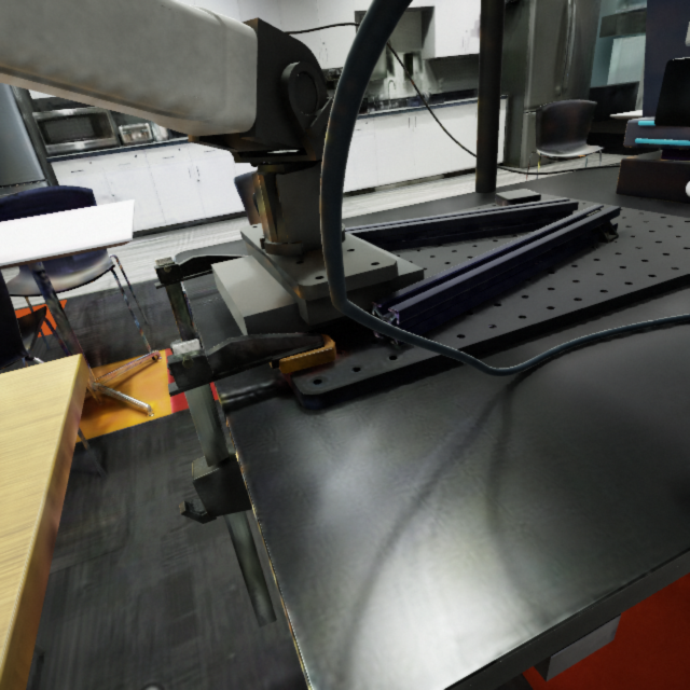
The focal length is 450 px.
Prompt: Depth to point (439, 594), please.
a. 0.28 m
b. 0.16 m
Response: b

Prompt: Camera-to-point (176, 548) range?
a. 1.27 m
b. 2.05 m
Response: a

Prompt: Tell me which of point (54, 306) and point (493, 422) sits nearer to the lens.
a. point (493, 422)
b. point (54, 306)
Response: a

